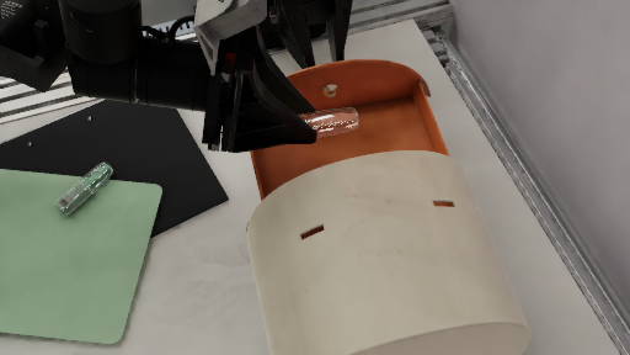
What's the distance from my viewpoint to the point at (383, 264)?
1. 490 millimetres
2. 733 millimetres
1. 490 millimetres
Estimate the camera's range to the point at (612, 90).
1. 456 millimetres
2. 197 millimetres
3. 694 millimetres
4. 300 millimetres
3. 694 millimetres
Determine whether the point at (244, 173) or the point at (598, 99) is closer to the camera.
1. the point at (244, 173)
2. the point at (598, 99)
2. the point at (598, 99)
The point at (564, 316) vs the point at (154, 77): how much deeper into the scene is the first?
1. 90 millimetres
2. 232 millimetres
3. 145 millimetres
2. 232 millimetres
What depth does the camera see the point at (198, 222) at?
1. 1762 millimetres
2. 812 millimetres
2. 812 millimetres
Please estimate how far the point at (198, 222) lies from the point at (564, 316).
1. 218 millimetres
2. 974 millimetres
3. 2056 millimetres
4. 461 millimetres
4. 461 millimetres
